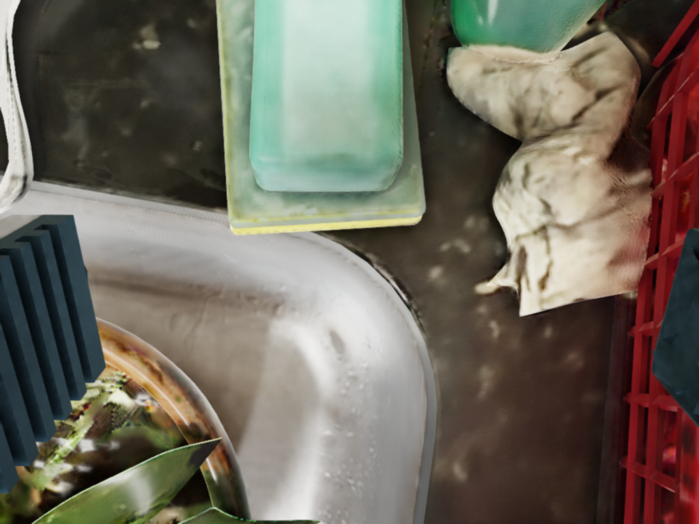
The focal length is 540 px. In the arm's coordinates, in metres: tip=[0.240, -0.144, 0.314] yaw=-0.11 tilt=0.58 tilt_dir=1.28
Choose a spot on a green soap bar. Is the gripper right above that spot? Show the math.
Green soap bar: at (306, 99)
Going straight down, the gripper lands at: (311, 336)
Gap right in the picture ~ -0.009 m
Gap up in the picture ~ 0.080 m
Picture right, in the arm's axes = (cos(yaw), sin(yaw)) = (cos(-0.11), sin(-0.11)) = (0.994, -0.110)
Picture up, in the arm's axes = (-sin(yaw), cos(yaw)) = (0.110, 0.994)
Move = gap right * picture right + gap up * picture up = -0.009 * (0.994, -0.110) + 0.080 * (0.110, 0.994) = (0.000, 0.081) m
New position = tip + move = (0.240, -0.144) + (0.000, 0.081) = (0.240, -0.063) m
Length of the move = sqrt(0.000**2 + 0.081**2) = 0.081 m
Lined up (within 0.02 m)? 0.081 >= 0.02, so no
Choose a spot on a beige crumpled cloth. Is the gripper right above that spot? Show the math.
Beige crumpled cloth: at (603, 202)
Going straight down, the gripper lands at: (311, 336)
Gap right in the picture ~ 0.109 m
Gap up in the picture ~ 0.051 m
Picture right, in the arm's axes = (cos(yaw), sin(yaw)) = (cos(-0.11), sin(-0.11)) = (0.994, -0.110)
Picture up, in the arm's axes = (-sin(yaw), cos(yaw)) = (0.110, 0.994)
Move = gap right * picture right + gap up * picture up = 0.109 * (0.994, -0.110) + 0.051 * (0.110, 0.994) = (0.114, 0.039) m
New position = tip + move = (0.240, -0.144) + (0.114, 0.039) = (0.354, -0.105) m
Length of the move = sqrt(0.114**2 + 0.039**2) = 0.120 m
Lined up (within 0.02 m)? 0.120 >= 0.02, so no
